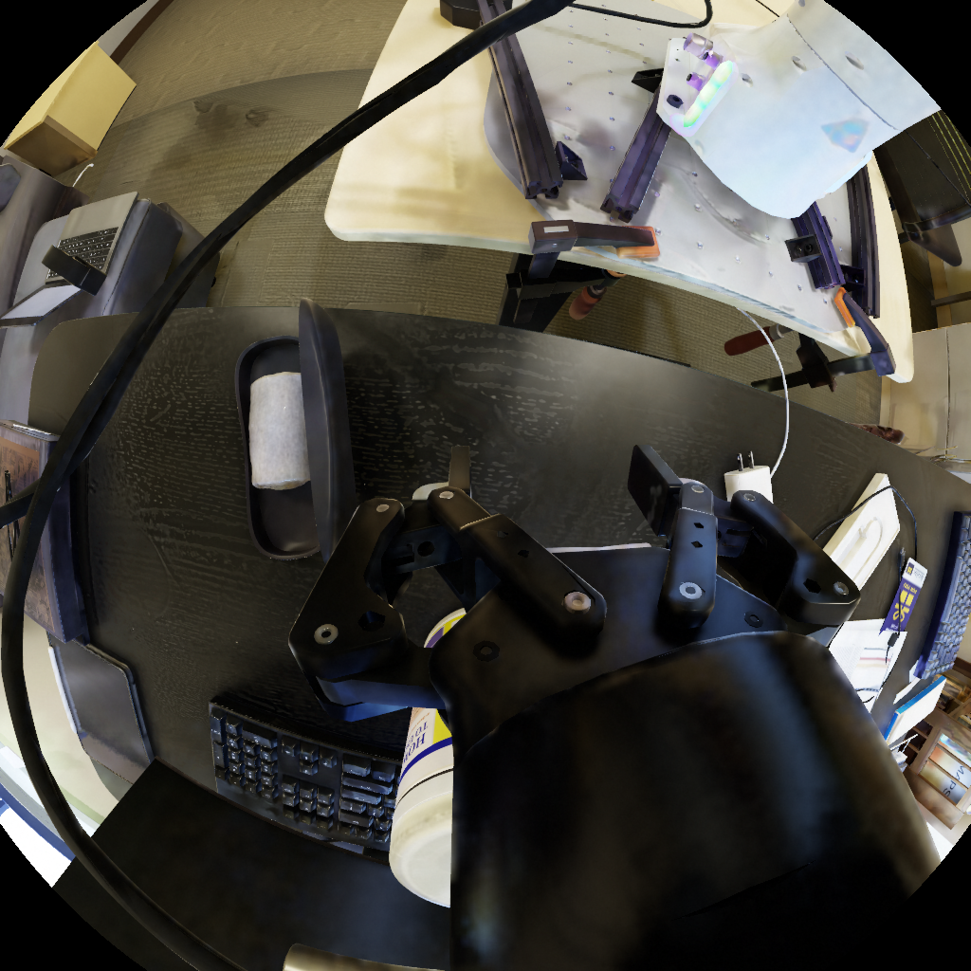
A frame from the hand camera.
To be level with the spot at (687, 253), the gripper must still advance 16.3 cm.
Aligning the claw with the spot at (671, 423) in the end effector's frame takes 13.3 cm right and 3.4 cm down.
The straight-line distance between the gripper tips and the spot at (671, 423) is 19.8 cm.
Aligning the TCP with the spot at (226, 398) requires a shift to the left.
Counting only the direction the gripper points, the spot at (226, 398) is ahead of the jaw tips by 14.6 cm.
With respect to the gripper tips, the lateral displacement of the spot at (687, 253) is 14.0 cm right.
